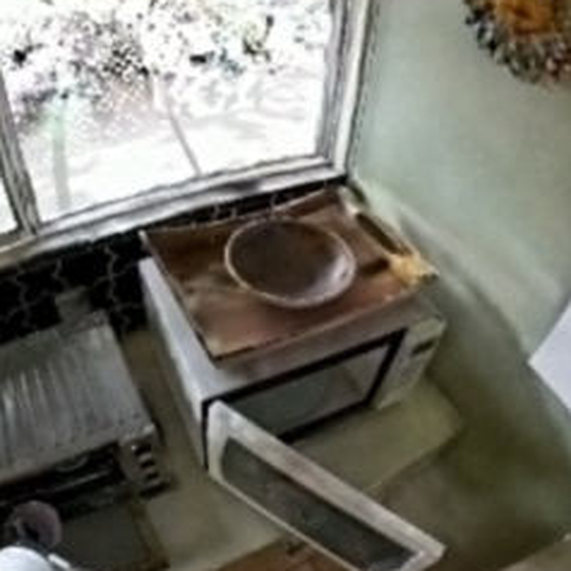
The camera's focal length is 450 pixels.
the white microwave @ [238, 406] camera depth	946 millimeters
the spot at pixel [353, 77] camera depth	1036 millimeters
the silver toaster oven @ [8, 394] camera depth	681 millimeters
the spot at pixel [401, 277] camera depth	939 millimeters
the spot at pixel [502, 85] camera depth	711 millimeters
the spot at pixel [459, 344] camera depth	1021 millimeters
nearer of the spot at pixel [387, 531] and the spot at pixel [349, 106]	the spot at pixel [387, 531]
